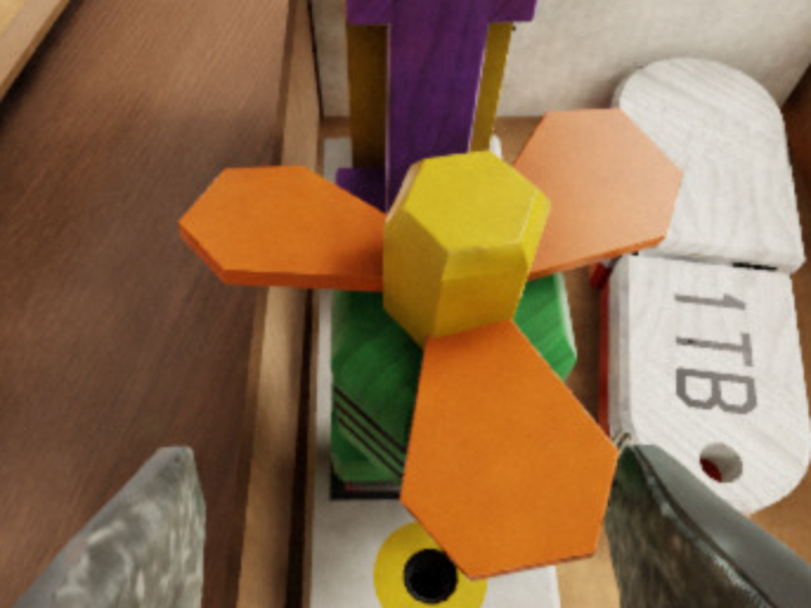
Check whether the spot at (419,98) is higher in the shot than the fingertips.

yes

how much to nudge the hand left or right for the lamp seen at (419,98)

0.4 cm right

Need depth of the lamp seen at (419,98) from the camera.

approximately 11.9 cm

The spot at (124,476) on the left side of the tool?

yes

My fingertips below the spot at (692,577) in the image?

no

